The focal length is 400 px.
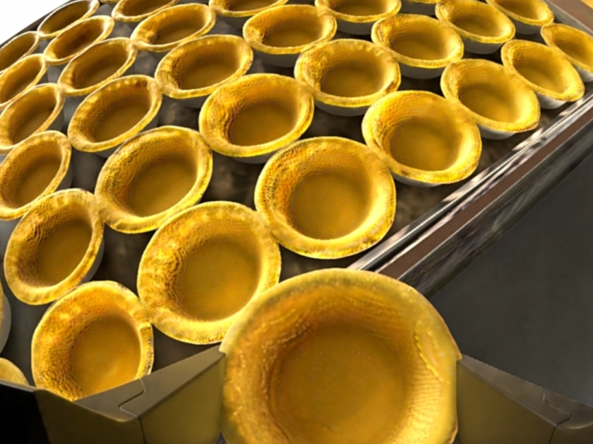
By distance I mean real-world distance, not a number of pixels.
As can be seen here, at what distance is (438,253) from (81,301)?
0.523ft

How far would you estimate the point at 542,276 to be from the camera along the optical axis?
0.591 ft

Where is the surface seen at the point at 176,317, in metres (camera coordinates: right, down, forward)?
(-0.049, 0.038, 0.155)

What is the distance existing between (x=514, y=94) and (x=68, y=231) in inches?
10.82

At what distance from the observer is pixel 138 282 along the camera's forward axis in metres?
0.16

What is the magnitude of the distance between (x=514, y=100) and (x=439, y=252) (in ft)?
0.42

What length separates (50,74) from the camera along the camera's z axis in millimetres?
284

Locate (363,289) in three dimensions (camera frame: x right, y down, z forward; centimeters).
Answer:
(1.8, 1.8, 10.5)

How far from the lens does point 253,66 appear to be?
25.6 cm

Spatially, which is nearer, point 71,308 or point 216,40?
point 71,308

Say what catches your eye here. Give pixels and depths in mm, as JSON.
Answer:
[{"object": "yellow tart shell", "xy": [341, 400], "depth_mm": 105}]

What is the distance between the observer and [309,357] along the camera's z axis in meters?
0.11

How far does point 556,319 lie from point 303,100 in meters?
0.17

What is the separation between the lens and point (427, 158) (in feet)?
0.67

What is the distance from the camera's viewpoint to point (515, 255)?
0.19 metres

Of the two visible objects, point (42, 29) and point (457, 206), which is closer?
point (457, 206)

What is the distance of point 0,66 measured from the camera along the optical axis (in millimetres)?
293

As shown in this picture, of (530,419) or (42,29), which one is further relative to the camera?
(42,29)
